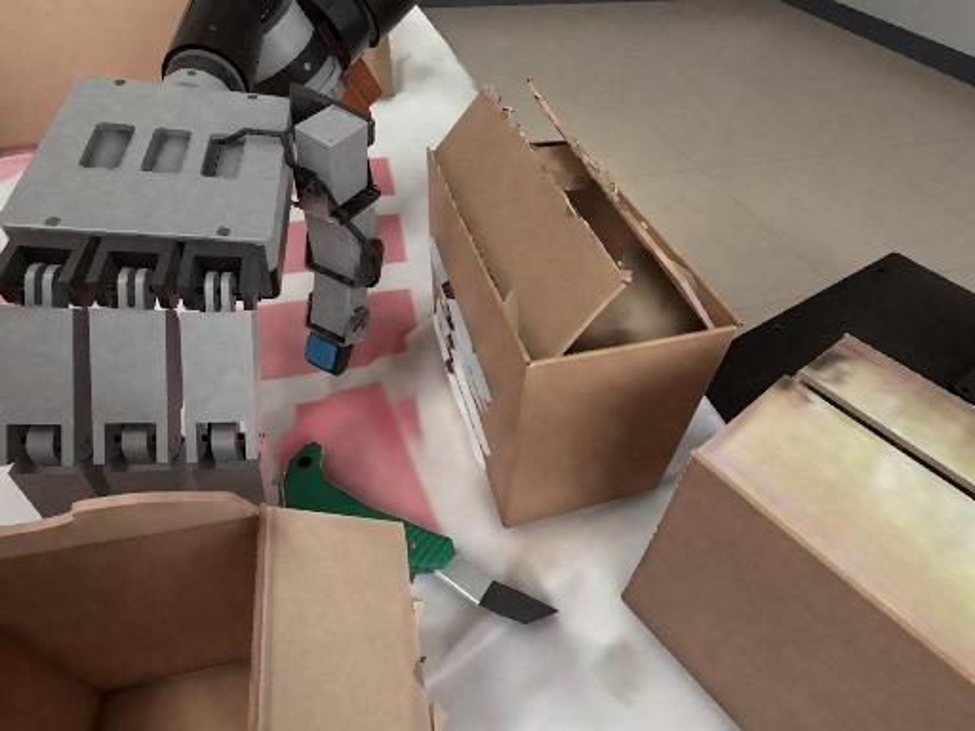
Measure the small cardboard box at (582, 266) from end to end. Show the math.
Physical size ≈ 25.2 cm
Edge pixels: (542, 97), (637, 494)
Size in the image = sqrt((637 - 542)^2 + (494 - 97)^2) = 408 px
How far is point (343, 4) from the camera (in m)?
0.414
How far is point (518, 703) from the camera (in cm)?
28.3
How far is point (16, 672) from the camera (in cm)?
21.8
